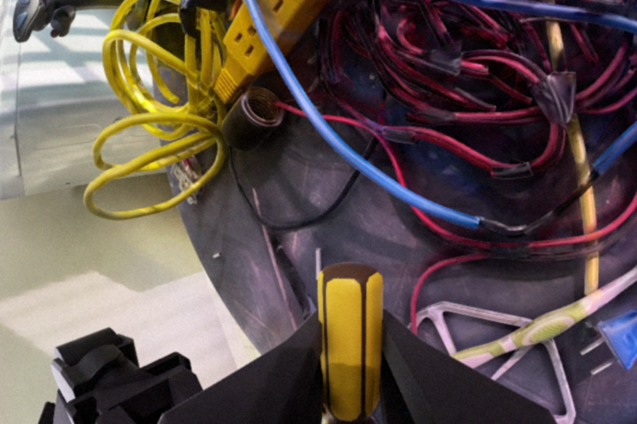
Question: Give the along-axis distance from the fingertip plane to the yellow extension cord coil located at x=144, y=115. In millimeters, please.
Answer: Estimated 150 millimeters.

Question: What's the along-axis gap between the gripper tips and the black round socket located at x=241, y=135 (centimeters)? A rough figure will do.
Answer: It's 17 centimeters.

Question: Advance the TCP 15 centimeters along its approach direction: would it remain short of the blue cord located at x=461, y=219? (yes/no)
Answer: No

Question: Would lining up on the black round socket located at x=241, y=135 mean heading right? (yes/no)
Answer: No

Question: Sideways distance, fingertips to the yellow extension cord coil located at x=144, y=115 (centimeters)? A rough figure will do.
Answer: Looks like 16 centimeters left.

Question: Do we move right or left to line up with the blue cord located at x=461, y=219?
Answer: Right, that's it.

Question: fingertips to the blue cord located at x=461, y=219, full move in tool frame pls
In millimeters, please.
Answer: Move the gripper 56 millimeters right, 15 millimeters up and 62 millimeters forward.

